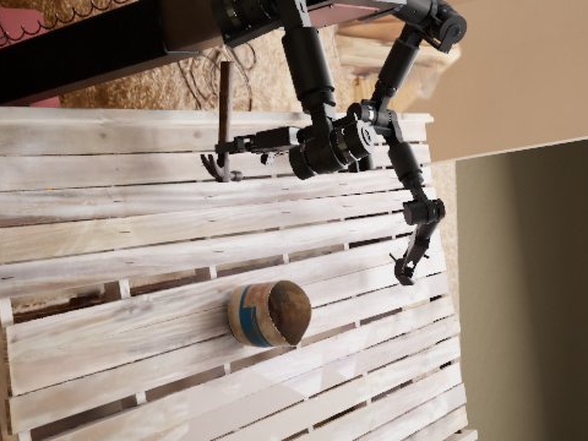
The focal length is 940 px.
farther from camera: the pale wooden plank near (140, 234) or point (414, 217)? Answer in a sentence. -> Of the pale wooden plank near (140, 234) and point (414, 217), the one with the larger depth is point (414, 217).
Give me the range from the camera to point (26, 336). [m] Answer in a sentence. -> Point (26, 336) appears at a camera distance of 1.9 meters.
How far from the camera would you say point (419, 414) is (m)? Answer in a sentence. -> From the lens, point (419, 414) is about 3.2 meters away.
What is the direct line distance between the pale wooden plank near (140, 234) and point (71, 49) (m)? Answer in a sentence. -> The 3D distance between the pale wooden plank near (140, 234) and point (71, 49) comes to 0.7 meters.
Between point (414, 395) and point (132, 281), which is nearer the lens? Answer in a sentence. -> Between point (132, 281) and point (414, 395), the one closer to the camera is point (132, 281).
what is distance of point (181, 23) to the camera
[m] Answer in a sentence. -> The camera is separated from point (181, 23) by 2.4 meters.
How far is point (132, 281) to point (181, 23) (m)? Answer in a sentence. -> Point (181, 23) lies at a distance from point (132, 281) of about 0.7 meters.
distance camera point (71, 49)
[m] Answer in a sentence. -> Point (71, 49) is at a depth of 2.6 meters.
